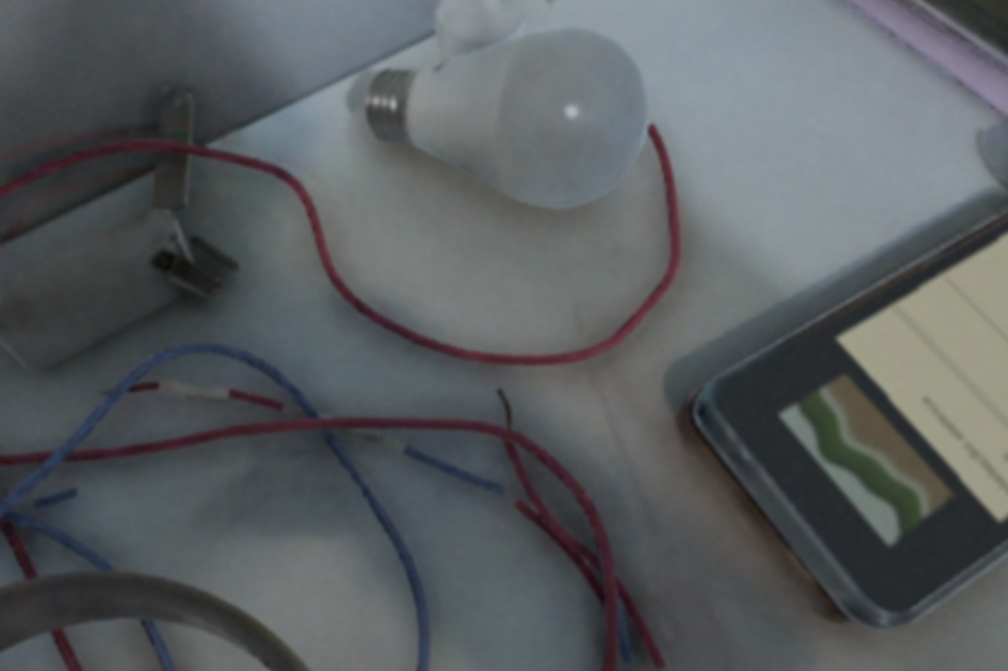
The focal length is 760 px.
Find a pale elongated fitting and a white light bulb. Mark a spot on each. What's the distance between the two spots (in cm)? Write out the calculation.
Pale elongated fitting: at (104, 299), depth ~ 23.6 cm
White light bulb: at (477, 109), depth ~ 24.1 cm
Offset across the image ~ 13.2 cm
Depth offset = 24.1 - 23.6 = 0.5 cm
Total distance = sqrt(offset across the image**2 + depth offset**2) = sqrt(13.2**2 + 0.5**2) = 13.2 cm
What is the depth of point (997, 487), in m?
0.213
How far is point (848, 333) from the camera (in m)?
0.232
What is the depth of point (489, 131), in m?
0.240
